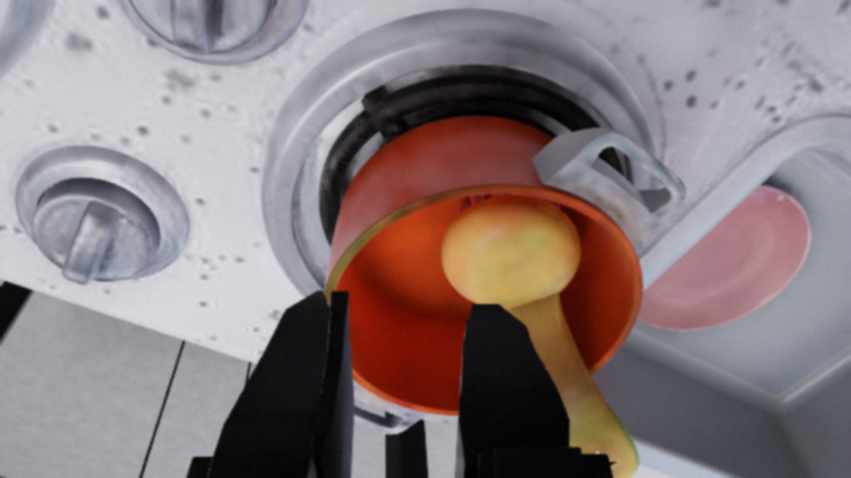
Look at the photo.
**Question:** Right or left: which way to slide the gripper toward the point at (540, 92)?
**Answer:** right

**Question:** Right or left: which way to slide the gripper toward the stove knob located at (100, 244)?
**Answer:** left

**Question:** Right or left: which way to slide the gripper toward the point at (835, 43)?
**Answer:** right

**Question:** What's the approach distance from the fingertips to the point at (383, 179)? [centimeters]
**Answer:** 4.3 cm

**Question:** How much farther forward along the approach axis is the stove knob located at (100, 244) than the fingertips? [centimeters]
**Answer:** 6.1 cm

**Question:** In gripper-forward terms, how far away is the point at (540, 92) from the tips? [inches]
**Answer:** 2.9 in

